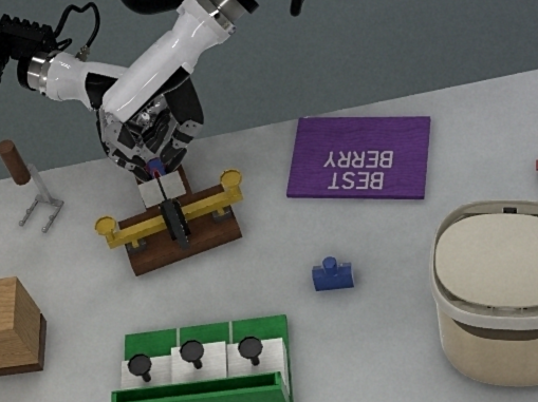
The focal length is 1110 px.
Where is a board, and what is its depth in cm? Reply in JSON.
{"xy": [390, 146], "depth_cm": 124.4}
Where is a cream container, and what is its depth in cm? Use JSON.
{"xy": [493, 321], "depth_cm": 95.8}
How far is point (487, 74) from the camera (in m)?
2.17
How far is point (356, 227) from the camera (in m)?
1.20
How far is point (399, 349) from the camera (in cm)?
110.1
